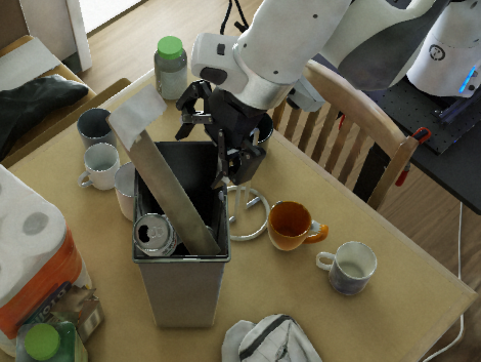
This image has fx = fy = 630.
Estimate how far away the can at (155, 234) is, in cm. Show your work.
Actual size: about 6.2 cm
Edges: (155, 213), (155, 256)
Apparent size = 256 - 213 = 43 px
Distance from the camera = focal length * actual size / apparent size = 630 * 6.2 / 43 = 90.8 cm
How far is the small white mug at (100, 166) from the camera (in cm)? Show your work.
Actual size: about 10.2 cm
Edges: (95, 187), (106, 143)
Apparent size = sqrt((106 - 95)^2 + (187 - 143)^2) = 45 px
Distance from the camera = focal length * actual size / apparent size = 630 * 10.2 / 45 = 142.8 cm
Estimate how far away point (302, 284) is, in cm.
128.2
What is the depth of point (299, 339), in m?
1.19
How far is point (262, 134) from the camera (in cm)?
146.9
